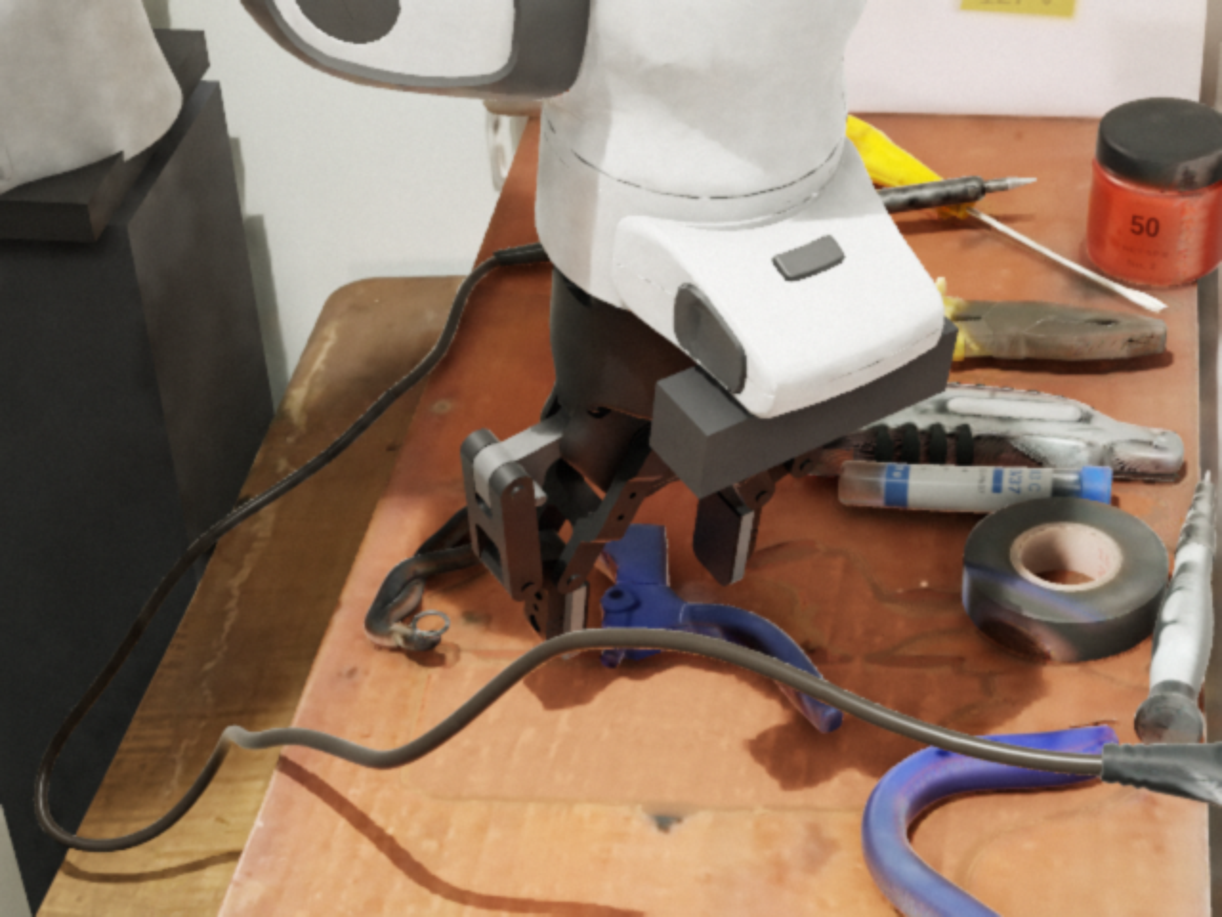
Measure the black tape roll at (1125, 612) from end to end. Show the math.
Real size ≈ 7.0 cm
Endpoints: (962, 578), (1168, 578)
Size in the image = 1168 - 962 = 206 px
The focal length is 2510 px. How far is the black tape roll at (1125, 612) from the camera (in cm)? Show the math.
Distance from the camera = focal length · real size / size in the image = 2510 · 7.0 / 206 = 85.3 cm
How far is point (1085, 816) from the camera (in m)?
0.798
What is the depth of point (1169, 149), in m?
1.015
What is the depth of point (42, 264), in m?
1.157
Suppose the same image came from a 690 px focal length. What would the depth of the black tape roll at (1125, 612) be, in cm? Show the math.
Distance from the camera = focal length · real size / size in the image = 690 · 7.0 / 206 = 23.4 cm
